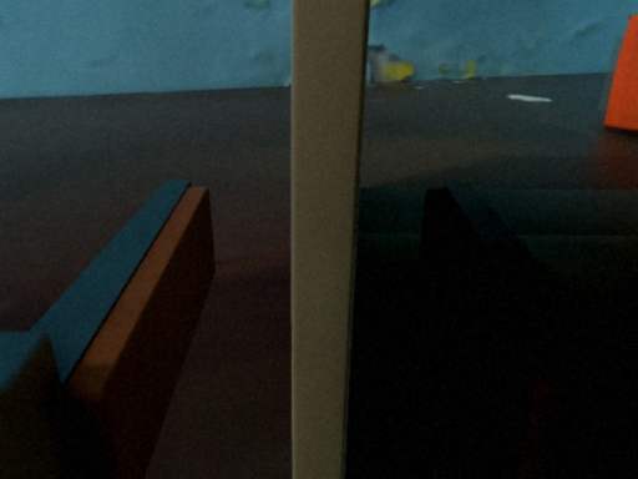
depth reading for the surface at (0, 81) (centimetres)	39.5
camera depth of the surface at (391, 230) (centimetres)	18.6
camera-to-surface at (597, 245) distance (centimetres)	17.7
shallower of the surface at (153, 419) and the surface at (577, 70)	surface at (153, 419)
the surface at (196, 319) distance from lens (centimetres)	7.5
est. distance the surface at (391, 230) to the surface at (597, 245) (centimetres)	6.7
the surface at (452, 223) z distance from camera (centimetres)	7.1
